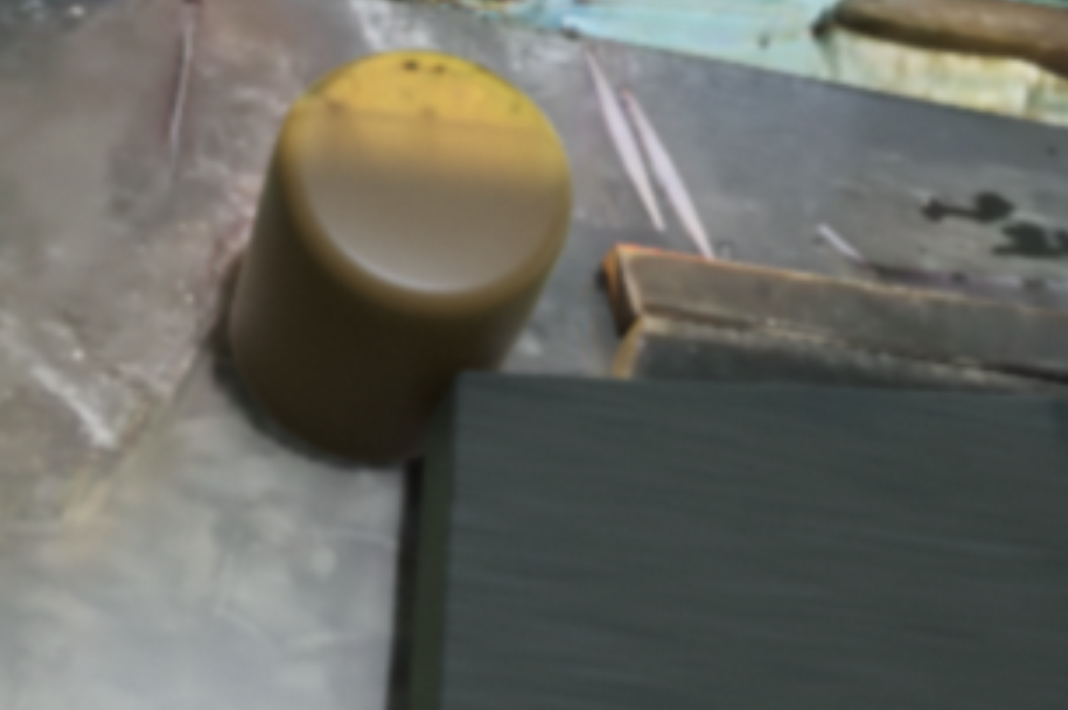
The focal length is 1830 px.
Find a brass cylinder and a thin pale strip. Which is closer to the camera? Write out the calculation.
Brass cylinder: at (376, 190), depth ≈ 32.5 cm
Thin pale strip: at (632, 169), depth ≈ 42.7 cm
Comparison: 32.5 < 42.7
Closer to the camera: brass cylinder
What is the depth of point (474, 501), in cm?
33.0
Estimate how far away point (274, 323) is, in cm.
34.9
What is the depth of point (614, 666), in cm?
32.0
